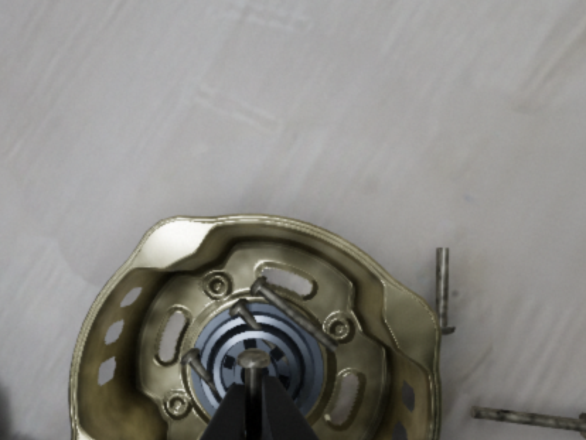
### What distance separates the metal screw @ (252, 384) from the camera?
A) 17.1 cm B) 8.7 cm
B

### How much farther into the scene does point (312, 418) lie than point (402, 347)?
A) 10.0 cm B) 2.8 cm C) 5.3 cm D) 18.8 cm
B

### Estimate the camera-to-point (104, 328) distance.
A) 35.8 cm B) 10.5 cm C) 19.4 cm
B

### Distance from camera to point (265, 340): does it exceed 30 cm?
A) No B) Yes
A

